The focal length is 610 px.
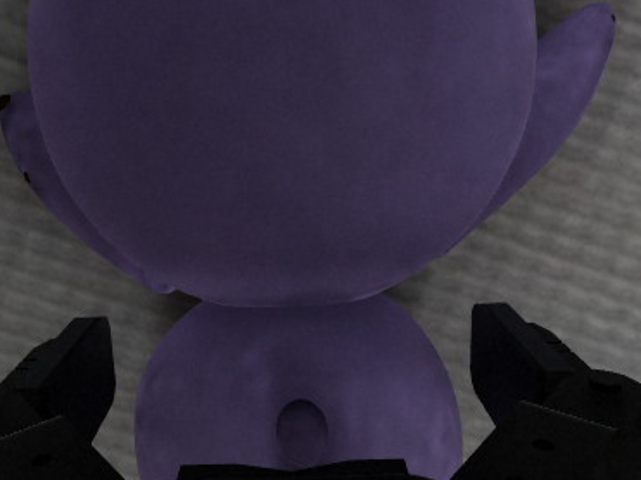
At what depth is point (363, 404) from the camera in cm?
13.2

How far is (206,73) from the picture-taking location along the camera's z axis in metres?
0.11

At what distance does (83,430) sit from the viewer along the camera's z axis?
12.2 centimetres

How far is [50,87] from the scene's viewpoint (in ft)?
0.41

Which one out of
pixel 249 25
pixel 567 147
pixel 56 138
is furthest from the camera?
pixel 567 147

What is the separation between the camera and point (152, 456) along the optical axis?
0.465ft

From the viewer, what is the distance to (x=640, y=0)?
195 mm

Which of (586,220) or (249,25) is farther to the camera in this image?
(586,220)

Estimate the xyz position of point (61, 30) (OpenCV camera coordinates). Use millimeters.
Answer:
(-53, -43, 118)

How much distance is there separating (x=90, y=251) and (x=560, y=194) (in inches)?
6.32

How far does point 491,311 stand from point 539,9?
11.1 cm

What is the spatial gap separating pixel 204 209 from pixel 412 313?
0.372 feet

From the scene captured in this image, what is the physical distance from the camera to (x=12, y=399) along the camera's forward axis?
0.323ft

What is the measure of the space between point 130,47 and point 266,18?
27 mm

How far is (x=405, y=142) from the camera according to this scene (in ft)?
0.39

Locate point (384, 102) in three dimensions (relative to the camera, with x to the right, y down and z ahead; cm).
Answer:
(1.2, -2.6, 11.4)

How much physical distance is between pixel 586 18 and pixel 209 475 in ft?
0.50

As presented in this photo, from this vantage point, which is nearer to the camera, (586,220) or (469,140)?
(469,140)

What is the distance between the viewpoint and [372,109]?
11.4 cm

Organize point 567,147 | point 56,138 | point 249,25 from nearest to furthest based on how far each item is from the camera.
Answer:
point 249,25 → point 56,138 → point 567,147

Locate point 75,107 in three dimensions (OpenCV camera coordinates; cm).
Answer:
(-5.1, -2.7, 12.0)

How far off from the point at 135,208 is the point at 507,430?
0.274ft

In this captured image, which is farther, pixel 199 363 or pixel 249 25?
pixel 199 363
